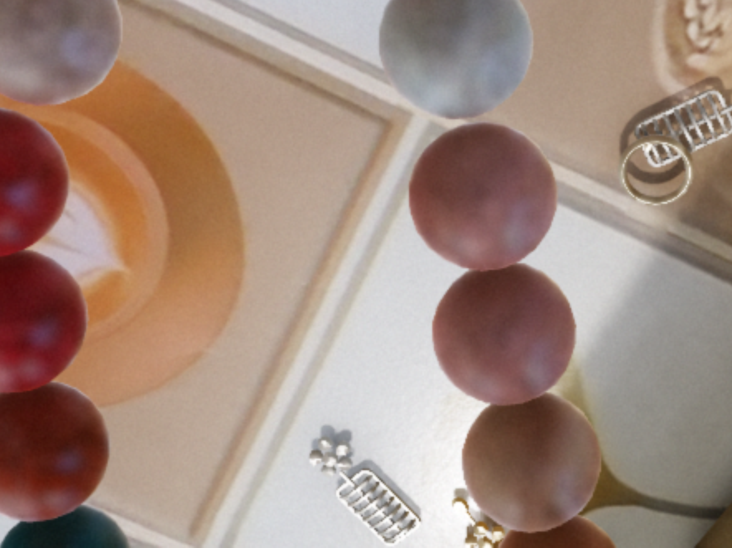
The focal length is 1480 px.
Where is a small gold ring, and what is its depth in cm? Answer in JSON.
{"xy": [663, 201], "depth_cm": 25.5}
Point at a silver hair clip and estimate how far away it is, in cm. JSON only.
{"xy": [664, 116], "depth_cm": 25.3}
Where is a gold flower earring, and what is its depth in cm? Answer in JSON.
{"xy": [477, 530], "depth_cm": 28.0}
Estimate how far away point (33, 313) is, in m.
0.09
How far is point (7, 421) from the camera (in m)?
0.10
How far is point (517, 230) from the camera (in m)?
0.09
